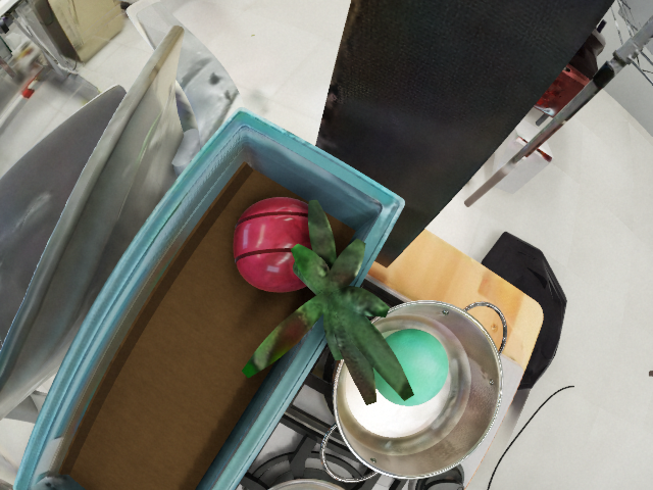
Going straight from the radish near column 277, row 240 to the spot at pixel column 451, row 39 covers 4.4 in.
From where the picture was taken, the radish near column 277, row 240 is about 6.1 in away.
The z-distance from the camera to the spot at pixel column 34, row 319 is 2.9 in.
The distance from the camera to the spot at pixel column 451, row 39 is 3.7 in.
From the look of it, the spot at pixel column 99, row 325 is 5.1 in from the camera.
Straight-line distance, the spot at pixel column 546, row 236 to the spot at pixel column 555, row 429: 26.7 in.
